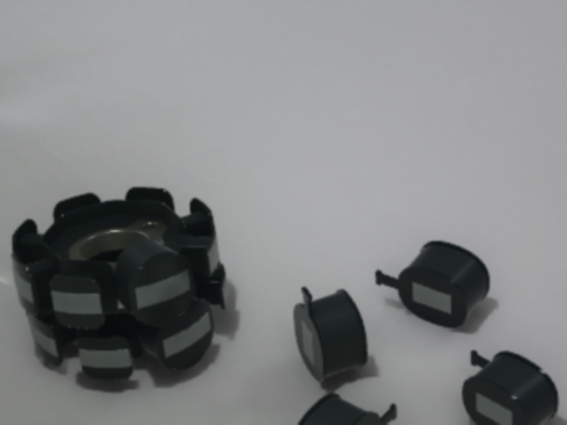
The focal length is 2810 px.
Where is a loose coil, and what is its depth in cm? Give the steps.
Position in the image: (439, 300)
Edges: (409, 310), (460, 247)
Size in pixels = sqrt((460 - 409)^2 + (310 - 247)^2) = 81 px
Physical size: about 3.5 cm
Distance from the camera = focal length * physical size / size in pixels = 2810 * 3.5 / 81 = 121.4 cm
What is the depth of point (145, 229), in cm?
117.6
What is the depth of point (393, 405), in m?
1.116
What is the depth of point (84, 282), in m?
1.120
